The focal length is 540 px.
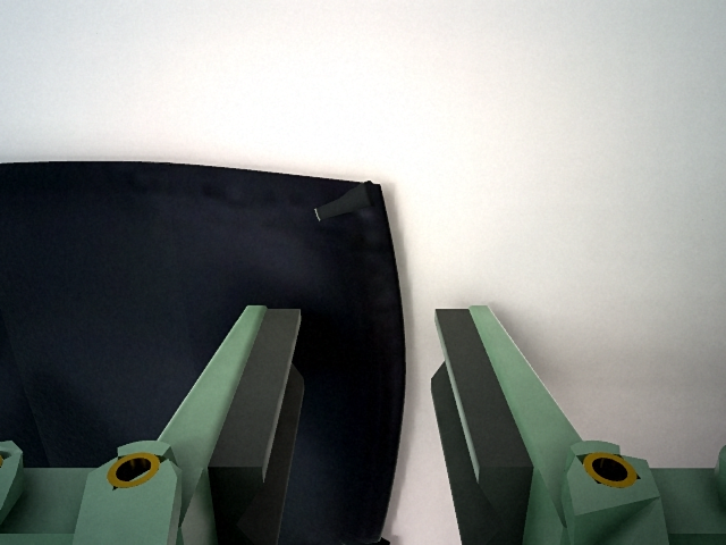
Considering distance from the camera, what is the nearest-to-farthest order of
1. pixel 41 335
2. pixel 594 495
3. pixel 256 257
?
pixel 594 495 < pixel 256 257 < pixel 41 335

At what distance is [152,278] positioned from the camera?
0.140m

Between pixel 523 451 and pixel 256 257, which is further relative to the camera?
pixel 256 257

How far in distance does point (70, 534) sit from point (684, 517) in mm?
73

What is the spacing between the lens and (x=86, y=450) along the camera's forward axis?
0.169 meters

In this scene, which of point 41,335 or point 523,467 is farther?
point 41,335

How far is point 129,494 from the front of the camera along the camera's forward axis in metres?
0.062

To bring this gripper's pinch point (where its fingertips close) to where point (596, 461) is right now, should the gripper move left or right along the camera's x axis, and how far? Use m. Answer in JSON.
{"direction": "right", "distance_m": 0.028}

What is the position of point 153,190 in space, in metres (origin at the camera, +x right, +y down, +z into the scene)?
(-0.051, -0.020, 0.131)

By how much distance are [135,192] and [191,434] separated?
7.5 cm

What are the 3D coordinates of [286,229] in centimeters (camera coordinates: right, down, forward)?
(-1.8, -1.0, 12.4)

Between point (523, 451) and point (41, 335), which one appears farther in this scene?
point (41, 335)

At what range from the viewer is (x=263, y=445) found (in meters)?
0.078

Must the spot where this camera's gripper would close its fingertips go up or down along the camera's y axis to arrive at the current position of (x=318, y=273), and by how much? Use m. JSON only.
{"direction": "up", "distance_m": 0.018}

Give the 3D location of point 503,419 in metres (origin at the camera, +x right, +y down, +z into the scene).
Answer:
(0.022, 0.023, 0.083)

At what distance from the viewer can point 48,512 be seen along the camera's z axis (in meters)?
0.065

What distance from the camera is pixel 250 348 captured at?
103mm

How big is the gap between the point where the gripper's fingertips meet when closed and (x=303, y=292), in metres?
0.021

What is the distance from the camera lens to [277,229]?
12.4 centimetres

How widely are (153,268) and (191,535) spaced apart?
0.281 ft

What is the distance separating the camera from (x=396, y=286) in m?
0.123

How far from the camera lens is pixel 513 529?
78 millimetres

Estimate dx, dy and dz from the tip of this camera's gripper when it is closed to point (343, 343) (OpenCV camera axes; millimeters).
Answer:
(-6, -1, 8)

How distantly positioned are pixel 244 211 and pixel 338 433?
6.3 centimetres

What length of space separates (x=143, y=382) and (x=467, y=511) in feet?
0.341

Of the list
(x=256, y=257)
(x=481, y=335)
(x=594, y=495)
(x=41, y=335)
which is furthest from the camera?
(x=41, y=335)

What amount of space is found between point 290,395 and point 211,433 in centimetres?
3.7
